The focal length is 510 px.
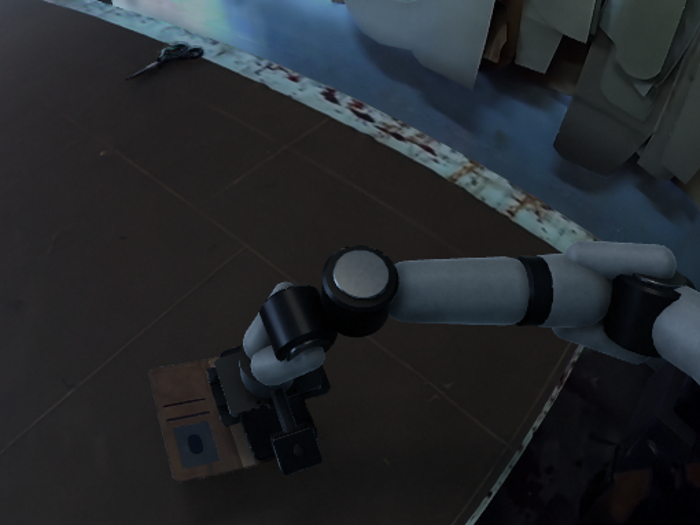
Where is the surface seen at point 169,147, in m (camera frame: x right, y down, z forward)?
(-0.389, -0.259, 1.040)

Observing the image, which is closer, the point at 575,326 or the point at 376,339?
the point at 575,326

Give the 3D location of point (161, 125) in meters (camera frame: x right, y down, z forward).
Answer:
(-0.429, -0.327, 1.089)

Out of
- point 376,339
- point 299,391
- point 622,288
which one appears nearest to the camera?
point 622,288

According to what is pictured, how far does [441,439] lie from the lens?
69.7cm

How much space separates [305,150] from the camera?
1.059 m

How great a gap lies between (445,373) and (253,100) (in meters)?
0.786

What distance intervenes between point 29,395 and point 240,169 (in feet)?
1.968

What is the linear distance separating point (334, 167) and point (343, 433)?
1.818 feet

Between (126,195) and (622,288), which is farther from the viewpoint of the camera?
(126,195)

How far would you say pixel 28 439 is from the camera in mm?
616

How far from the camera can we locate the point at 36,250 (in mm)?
838

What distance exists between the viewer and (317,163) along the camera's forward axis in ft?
3.391

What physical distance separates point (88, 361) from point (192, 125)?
0.613 meters

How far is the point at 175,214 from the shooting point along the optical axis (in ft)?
3.009

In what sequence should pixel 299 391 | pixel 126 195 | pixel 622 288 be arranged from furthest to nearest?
1. pixel 126 195
2. pixel 299 391
3. pixel 622 288

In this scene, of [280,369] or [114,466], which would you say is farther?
[114,466]

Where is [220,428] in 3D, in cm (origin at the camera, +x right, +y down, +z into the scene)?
(-15.2, 19.9, 56.6)

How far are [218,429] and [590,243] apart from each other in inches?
17.95

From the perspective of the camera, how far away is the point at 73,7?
61.73 inches

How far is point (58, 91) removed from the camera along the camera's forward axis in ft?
3.883

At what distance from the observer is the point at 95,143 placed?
1041mm

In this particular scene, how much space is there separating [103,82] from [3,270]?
65.5 cm
